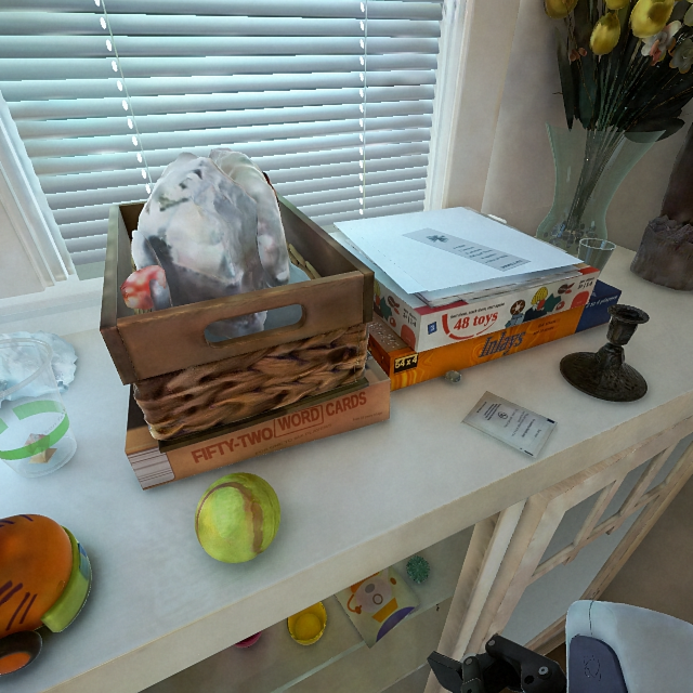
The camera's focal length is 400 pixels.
Query: Less than 27 inches between the lens and the brown woven basket @ column 260, row 389?
Result: Yes.
Query: Less than 44 inches between the lens and the surface at column 624, row 219?
Result: Yes.
Query: Less than 4 inches between the lens and the tennis ball @ column 233, row 534?
Result: No.
Query: Less than 44 inches between the lens and the white papers @ column 486, row 229?
Result: Yes.
Query: Less than 51 inches between the lens and the surface at column 605, row 10?
Result: Yes.
Query: Less than 30 inches between the lens and the surface at column 18, row 235?
Result: Yes.
